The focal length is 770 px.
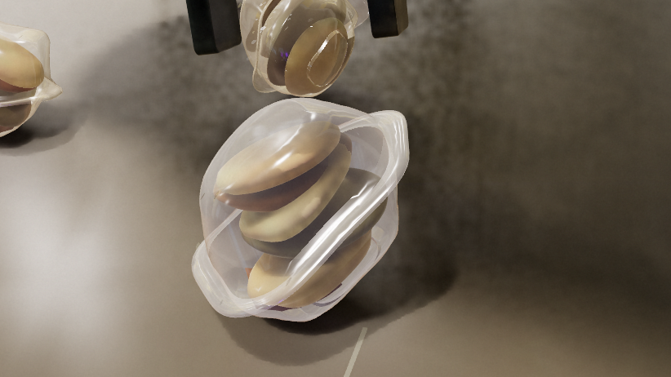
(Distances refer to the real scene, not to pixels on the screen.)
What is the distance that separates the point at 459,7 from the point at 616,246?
0.542ft

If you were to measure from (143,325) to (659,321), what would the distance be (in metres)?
0.09

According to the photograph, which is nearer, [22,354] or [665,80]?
[22,354]

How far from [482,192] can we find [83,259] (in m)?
0.09

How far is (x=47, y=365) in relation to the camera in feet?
0.45

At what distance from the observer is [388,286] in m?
0.14

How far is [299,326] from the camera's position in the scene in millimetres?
138

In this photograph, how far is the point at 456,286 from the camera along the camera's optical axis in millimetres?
143

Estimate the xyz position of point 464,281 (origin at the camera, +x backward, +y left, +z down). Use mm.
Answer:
(-144, -24, 17)

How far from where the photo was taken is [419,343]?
13.0 centimetres

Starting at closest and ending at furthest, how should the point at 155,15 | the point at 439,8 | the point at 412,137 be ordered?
the point at 412,137 → the point at 439,8 → the point at 155,15

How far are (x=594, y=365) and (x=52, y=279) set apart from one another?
10.7 centimetres

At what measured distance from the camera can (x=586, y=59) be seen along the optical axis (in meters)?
0.23

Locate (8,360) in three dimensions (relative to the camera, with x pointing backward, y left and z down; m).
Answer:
(-0.139, 0.058, 0.031)

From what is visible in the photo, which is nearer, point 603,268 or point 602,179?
point 603,268

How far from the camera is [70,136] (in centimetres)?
22.6

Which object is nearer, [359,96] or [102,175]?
[102,175]

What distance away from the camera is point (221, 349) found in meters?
0.14

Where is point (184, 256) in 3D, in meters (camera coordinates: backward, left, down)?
(-0.162, 0.031, 0.014)

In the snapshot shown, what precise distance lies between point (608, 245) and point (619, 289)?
0.01 meters

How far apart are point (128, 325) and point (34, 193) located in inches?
2.69

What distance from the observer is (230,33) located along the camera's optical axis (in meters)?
0.23

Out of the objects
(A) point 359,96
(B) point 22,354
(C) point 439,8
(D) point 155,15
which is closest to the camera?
(B) point 22,354
